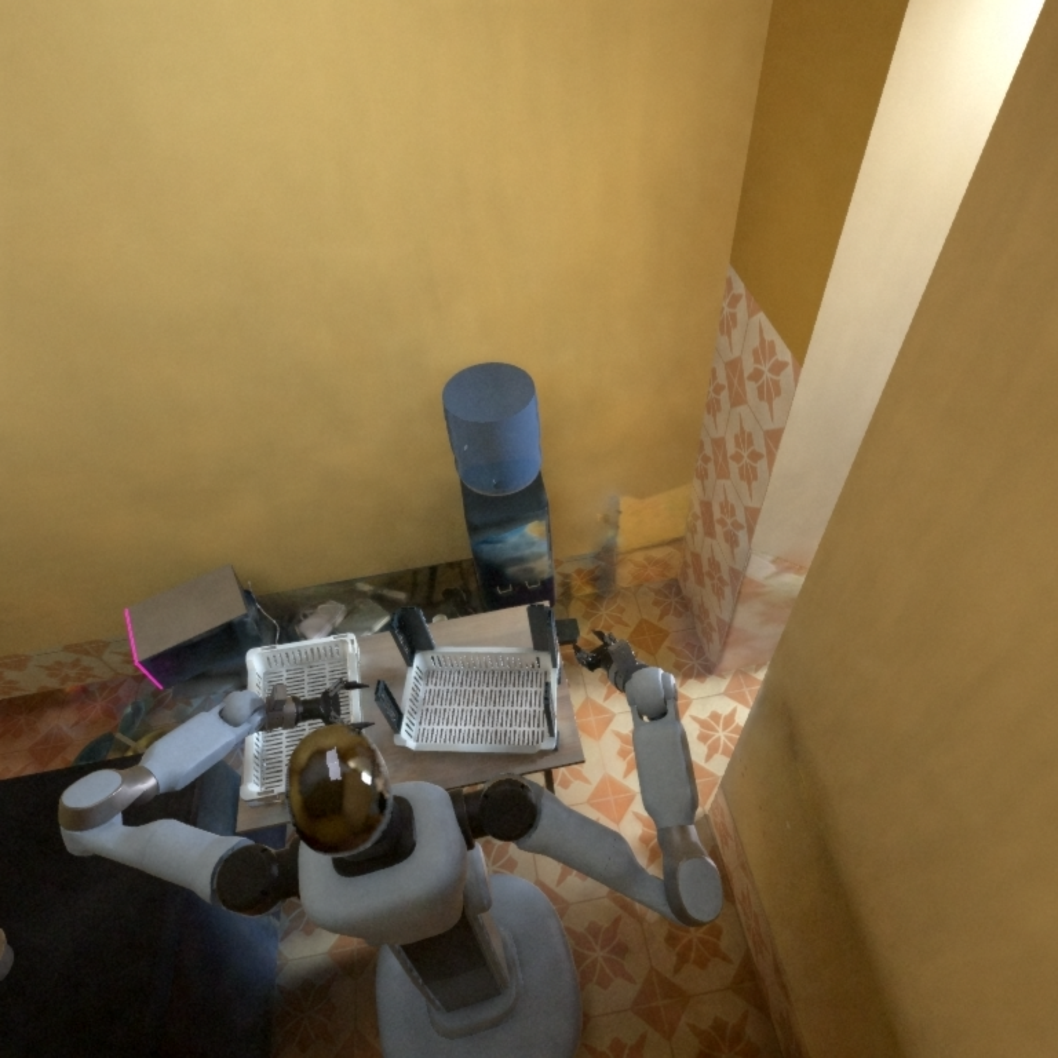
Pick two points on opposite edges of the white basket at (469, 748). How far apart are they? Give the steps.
Real size ≈ 29.0 cm
Opposite edges: (475, 647), (475, 753)
Size in pixels = 753 - 647 = 106 px
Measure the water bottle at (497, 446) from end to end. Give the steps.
Real size ≈ 38.3 cm
Opposite edges: (482, 363), (506, 494)
Size in pixels = √((506 - 482)² + (494 - 363)²) = 133 px
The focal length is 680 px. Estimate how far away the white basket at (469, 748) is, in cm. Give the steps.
Depth = focal length × real size / size in pixels = 680 × 29.0 / 106 = 186.0 cm
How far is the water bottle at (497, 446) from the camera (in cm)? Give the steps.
Depth = focal length × real size / size in pixels = 680 × 38.3 / 133 = 195.8 cm
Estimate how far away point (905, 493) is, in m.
0.932
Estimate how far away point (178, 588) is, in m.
2.333
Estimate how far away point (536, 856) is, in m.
2.321
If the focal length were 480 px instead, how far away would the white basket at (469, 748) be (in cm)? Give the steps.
Depth = focal length × real size / size in pixels = 480 × 29.0 / 106 = 131.3 cm
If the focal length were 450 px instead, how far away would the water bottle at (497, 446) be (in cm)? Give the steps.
Depth = focal length × real size / size in pixels = 450 × 38.3 / 133 = 129.6 cm
